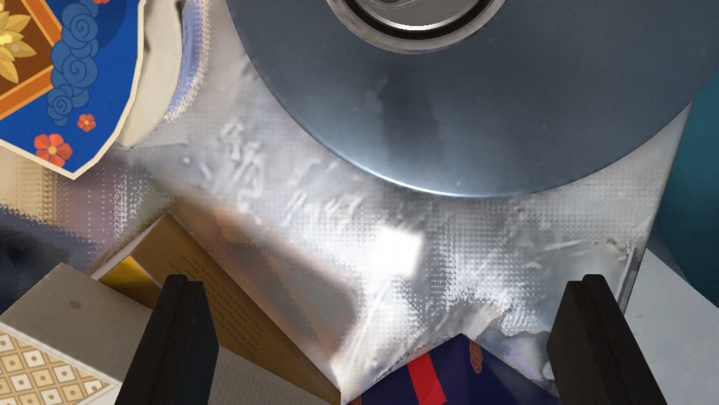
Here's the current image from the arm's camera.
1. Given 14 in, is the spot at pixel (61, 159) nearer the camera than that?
Yes
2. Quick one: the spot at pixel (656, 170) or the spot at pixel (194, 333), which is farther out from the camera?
The spot at pixel (656, 170)
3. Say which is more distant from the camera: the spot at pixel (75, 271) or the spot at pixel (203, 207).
The spot at pixel (203, 207)
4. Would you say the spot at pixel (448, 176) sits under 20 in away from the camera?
Yes
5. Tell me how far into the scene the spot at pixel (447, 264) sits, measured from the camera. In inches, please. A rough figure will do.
13 in
